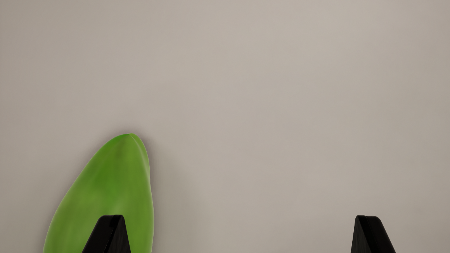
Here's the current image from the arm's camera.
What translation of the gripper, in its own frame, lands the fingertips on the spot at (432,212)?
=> Right by 0.112 meters / down by 0.067 meters / forward by 0.085 meters
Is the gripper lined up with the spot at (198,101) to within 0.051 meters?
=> Yes
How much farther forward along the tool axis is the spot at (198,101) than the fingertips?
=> 0.106 meters
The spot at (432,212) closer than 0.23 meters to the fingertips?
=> Yes
